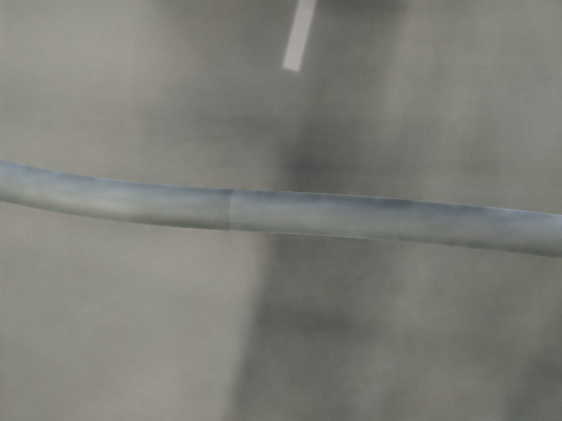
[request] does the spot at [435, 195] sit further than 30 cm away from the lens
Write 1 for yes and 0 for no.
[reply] 0
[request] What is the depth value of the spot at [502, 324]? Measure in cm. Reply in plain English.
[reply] In this image, the depth of the spot at [502, 324] is roughly 16.9 cm.
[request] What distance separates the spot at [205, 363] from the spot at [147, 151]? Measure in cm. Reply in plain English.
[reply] The distance of the spot at [205, 363] from the spot at [147, 151] is about 5.5 cm.
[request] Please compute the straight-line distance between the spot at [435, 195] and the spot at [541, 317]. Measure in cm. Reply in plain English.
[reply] The 3D distance between the spot at [435, 195] and the spot at [541, 317] comes to 4.5 cm.
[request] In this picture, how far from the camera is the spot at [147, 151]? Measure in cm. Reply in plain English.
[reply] The estimated depth of the spot at [147, 151] from the camera is 15.3 cm.
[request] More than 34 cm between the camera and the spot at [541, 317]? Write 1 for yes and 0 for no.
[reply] 0
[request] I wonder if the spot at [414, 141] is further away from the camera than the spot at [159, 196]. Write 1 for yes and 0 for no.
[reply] 1
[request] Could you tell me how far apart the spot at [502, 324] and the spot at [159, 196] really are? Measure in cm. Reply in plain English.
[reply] From the spot at [502, 324] to the spot at [159, 196] it is 10.7 cm.
